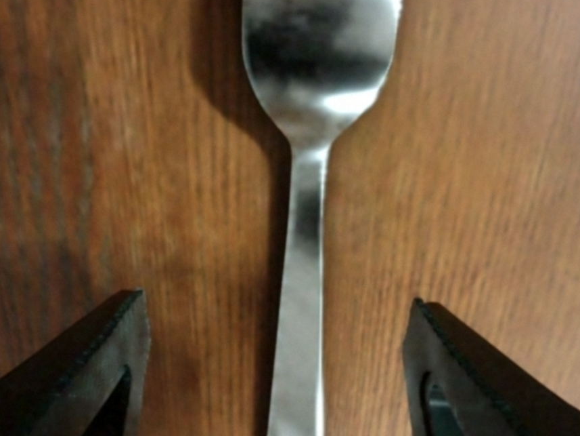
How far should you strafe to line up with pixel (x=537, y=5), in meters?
Right 0.049 m
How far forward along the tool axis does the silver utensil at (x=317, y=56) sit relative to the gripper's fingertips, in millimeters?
20 mm
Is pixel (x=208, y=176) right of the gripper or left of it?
Left
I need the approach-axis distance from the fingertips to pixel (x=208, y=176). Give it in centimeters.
3.4 cm
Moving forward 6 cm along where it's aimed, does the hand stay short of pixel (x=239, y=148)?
No
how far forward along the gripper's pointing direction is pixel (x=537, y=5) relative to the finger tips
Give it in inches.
1.5 in
